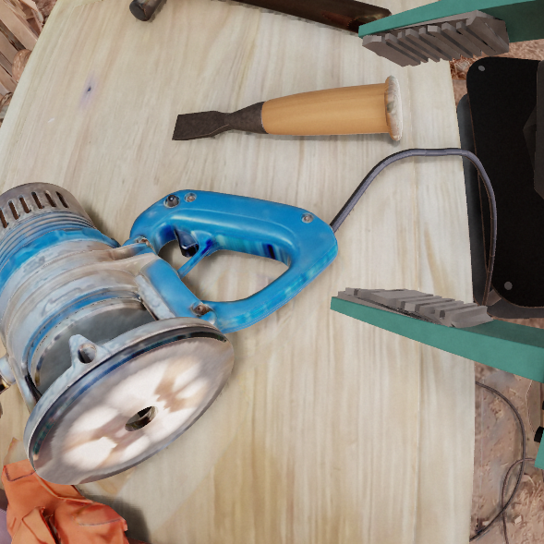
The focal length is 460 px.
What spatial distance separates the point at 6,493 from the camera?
0.292 metres

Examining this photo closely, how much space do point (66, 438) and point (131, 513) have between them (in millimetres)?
141

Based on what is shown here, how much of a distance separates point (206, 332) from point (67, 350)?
87mm

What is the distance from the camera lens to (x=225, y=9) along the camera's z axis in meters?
0.426

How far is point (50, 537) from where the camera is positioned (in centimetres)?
24.6

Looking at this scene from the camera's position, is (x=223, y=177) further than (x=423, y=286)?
Yes

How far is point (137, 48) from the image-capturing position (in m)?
0.433

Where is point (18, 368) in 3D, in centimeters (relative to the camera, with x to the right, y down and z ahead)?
(-15.8, 6.3, 25.5)

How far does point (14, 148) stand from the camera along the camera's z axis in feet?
1.437

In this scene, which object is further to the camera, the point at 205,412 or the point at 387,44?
the point at 205,412

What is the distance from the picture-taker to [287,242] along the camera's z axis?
312mm

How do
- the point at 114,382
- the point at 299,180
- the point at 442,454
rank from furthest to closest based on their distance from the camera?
the point at 299,180
the point at 442,454
the point at 114,382

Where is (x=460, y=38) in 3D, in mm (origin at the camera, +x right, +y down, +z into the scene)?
(55, -68, 114)

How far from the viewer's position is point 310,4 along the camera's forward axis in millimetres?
379

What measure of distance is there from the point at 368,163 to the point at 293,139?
0.066 metres

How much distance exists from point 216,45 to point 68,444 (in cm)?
37.3

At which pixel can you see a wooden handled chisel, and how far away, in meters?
(342, 114), 0.325 meters

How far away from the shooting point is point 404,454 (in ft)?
0.957
